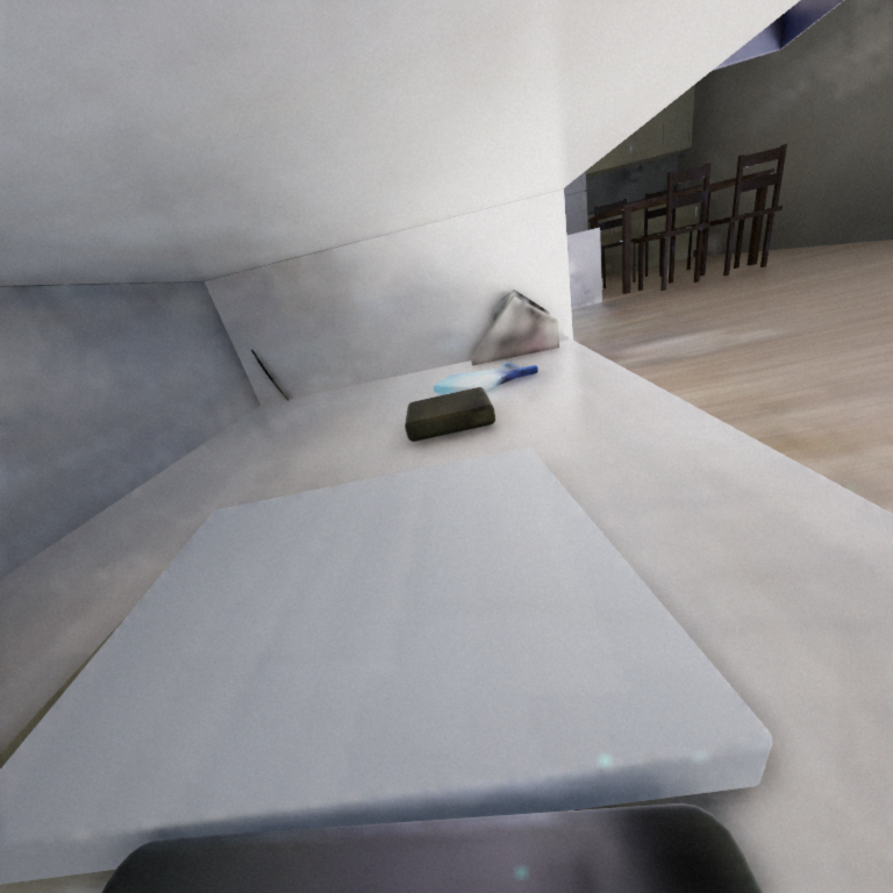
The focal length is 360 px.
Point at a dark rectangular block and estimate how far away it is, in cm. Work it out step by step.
Position in the image: (433, 413)
Opposite edges: (404, 423), (491, 404)
Size in the image = sqrt((491 - 404)^2 + (423 - 404)^2) = 89 px
True size: about 6.7 cm
Distance from the camera = focal length * true size / size in the image = 360 * 6.7 / 89 = 27.1 cm
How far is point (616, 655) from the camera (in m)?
0.081
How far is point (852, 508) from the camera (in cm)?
13.3
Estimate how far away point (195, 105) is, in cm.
10.6
